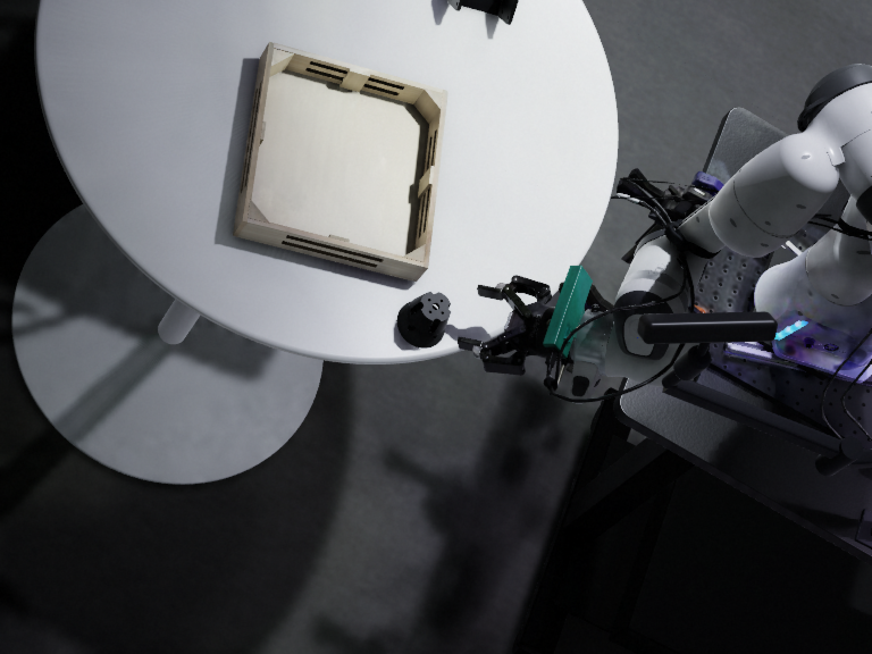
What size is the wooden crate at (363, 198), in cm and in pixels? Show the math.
Actual size ≈ 28.9 cm
Edge pixels: (247, 138), (438, 185)
Apparent size = sqrt((438 - 247)^2 + (185 - 138)^2) = 197 px
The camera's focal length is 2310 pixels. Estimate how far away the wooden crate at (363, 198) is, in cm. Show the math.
Distance = focal length * actual size / apparent size = 2310 * 28.9 / 197 = 338.9 cm
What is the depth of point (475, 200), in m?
3.47
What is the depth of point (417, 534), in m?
4.42
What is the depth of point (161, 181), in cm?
329.8
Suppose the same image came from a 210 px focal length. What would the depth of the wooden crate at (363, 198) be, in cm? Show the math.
Distance = focal length * actual size / apparent size = 210 * 28.9 / 197 = 30.8 cm
